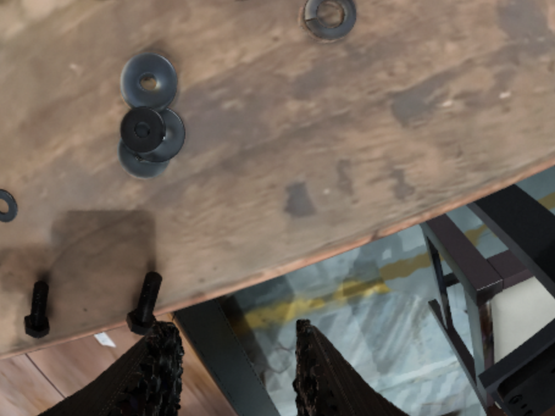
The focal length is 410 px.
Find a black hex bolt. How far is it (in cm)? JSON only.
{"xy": [35, 325], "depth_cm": 17.5}
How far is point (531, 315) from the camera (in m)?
0.587
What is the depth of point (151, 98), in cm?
13.9
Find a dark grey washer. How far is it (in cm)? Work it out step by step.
Location: (175, 142)
Edge pixels: (150, 162), (179, 116)
Span in the image = sqrt((179 - 150)^2 + (162 - 116)^2) = 54 px
True span: about 2.0 cm
Distance = focal length * true span / span in the image = 410 * 2.0 / 54 = 15.2 cm
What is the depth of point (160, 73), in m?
0.135
